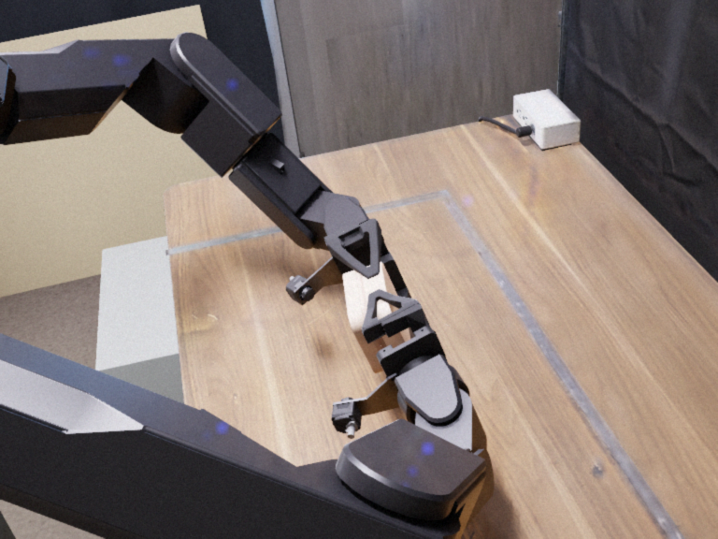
1. How far away does the white power box at pixel column 548, row 127 sit from the point where this was shot? Tell me briefly.
1.49 metres or so.
2. Camera-to-surface at column 105, row 493 range? Answer in a sentence.
It's 0.52 metres away.
3. Determine the distance from the surface at column 83, row 142 to the white power box at pixel column 548, row 127. Tell me briefly.
roughly 1.63 metres
4. Report the depth value at the surface at column 261, row 527. Tell me briefly.
Estimated at 0.53 metres.
5. Could you figure out which of the surface at column 535, row 395 and the surface at column 577, row 25 is farther away? Answer in a sentence.
I think the surface at column 577, row 25.
6. Need depth of the surface at column 57, row 219 from the camera. Tell me briefly.
Close to 2.75 metres.
7. Is the surface at column 83, row 142 in excess of 4 metres from the lens? Yes or no?
no
